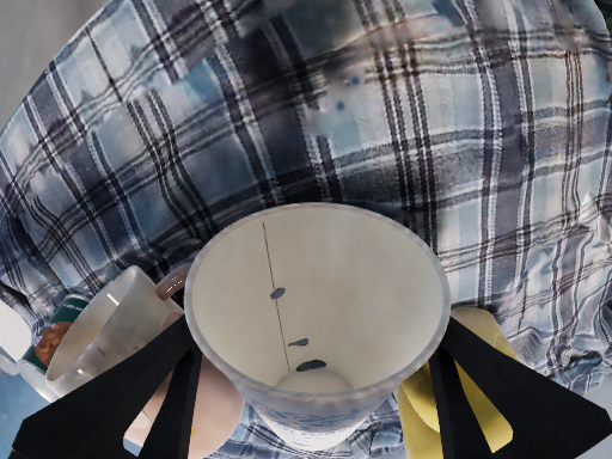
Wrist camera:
Query: So how far is the white paper cup located at [389, 299] from the spot at [230, 65]?
Result: 12.3 cm
Query: So how far is the spot at [597, 384] from the spot at [54, 249]?
Result: 53.0 cm
Query: So how far is the spot at [319, 282] from the spot at [50, 155]?
Result: 16.6 cm
Query: So how far is the spot at [409, 75] from the spot at [51, 193]?
Result: 19.6 cm
